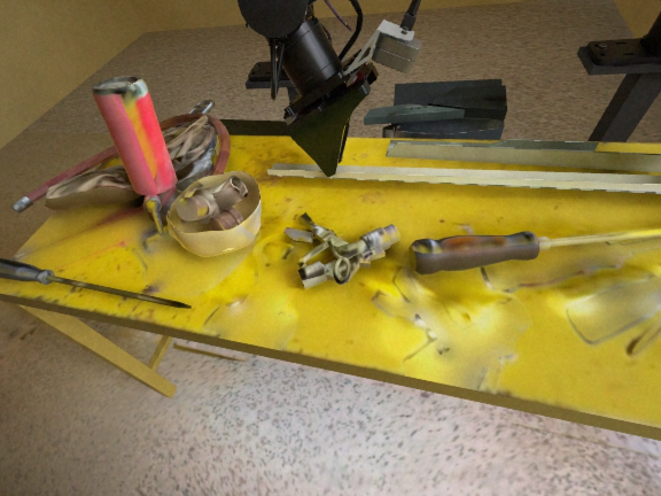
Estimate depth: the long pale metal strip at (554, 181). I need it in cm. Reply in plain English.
The depth is 39.6 centimeters.
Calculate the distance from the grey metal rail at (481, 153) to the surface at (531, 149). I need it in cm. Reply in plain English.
I get 5.7 centimeters.
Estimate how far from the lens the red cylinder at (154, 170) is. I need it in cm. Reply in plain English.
41.2 centimeters or so.
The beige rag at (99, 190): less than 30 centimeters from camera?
no
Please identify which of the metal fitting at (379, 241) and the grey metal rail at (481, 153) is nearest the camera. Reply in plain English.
The metal fitting, I think.
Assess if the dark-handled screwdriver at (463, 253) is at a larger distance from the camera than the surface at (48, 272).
no
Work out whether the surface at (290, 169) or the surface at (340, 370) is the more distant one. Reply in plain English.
The surface at (290, 169), I'd say.
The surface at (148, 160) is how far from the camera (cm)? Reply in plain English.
40.1 centimeters from the camera.
